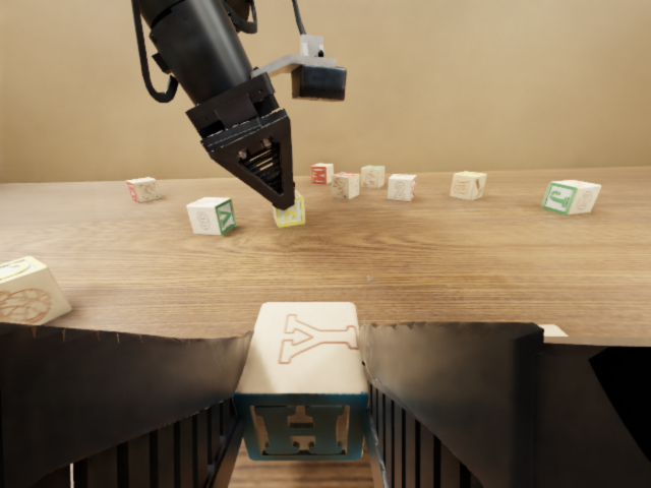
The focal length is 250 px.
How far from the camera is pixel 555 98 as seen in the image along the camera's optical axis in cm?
45.1

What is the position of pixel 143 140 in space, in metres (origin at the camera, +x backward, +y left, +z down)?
(-0.495, 0.354, -0.201)

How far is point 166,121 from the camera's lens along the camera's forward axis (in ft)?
1.573

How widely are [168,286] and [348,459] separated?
0.510 ft

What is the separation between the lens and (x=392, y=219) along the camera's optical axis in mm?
274

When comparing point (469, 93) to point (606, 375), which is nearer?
point (606, 375)

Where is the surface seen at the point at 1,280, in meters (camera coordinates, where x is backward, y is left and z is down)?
(-0.127, 0.162, 0.018)

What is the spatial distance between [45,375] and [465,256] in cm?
21.7

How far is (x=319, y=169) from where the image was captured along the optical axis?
1.411 feet

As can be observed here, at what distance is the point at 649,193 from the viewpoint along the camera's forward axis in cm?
32.9

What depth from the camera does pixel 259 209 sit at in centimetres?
31.8

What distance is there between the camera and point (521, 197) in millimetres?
330

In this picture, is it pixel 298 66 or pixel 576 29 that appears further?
pixel 576 29

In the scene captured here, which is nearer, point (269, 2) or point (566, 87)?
point (269, 2)

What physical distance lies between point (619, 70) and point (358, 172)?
1.532 feet

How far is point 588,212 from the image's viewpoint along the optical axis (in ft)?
0.893

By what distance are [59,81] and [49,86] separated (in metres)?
0.024

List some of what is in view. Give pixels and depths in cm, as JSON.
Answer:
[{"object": "white block", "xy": [202, 211], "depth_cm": 23.7}]
